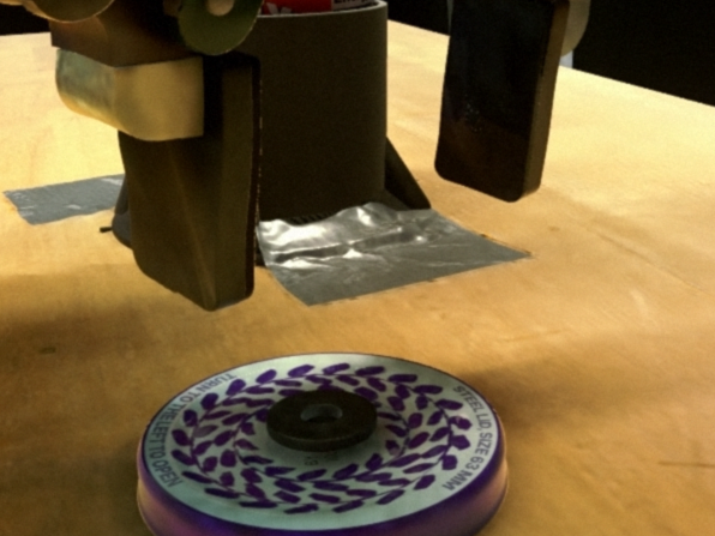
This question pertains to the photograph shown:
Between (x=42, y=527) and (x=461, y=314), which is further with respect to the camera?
(x=461, y=314)

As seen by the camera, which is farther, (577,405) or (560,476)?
(577,405)

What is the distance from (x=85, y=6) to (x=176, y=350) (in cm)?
13.2

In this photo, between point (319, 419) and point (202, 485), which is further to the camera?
point (319, 419)

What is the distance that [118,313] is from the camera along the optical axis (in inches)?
10.03

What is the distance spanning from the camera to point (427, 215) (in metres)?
0.314

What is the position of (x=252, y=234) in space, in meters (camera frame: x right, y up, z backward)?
(-0.015, 0.005, -0.141)

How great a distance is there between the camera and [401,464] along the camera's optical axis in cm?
16.7

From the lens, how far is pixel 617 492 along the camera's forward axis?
17.1 cm

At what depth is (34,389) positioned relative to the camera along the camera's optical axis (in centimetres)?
21.5

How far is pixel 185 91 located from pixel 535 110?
0.075 metres

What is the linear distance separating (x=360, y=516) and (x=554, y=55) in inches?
3.46

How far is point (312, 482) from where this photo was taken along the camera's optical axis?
6.40 inches

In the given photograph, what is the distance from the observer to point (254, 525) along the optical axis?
14.9 centimetres

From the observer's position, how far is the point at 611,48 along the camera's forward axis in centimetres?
100.0

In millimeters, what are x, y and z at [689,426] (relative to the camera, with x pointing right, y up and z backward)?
(64, -31, -192)

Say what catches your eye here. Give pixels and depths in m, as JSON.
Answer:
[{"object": "washer", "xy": [337, 404], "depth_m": 0.179}]

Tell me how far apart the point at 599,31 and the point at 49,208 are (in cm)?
78.2
